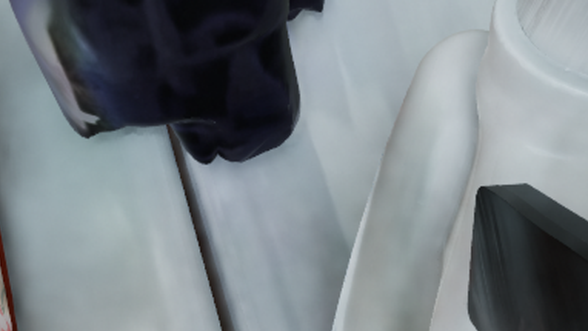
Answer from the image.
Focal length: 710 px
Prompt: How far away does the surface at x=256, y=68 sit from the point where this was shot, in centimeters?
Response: Looks like 45.4 cm.

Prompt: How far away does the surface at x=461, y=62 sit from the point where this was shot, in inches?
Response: Depth: 11.0 in.

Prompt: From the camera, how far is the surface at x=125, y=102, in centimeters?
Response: It's 43.9 cm away.

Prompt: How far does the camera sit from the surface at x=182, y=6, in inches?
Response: The camera is 16.4 in from the surface at x=182, y=6.

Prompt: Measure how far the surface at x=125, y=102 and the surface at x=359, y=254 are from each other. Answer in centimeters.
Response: Somewhere around 20.5 cm.

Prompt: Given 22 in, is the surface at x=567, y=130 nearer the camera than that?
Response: yes

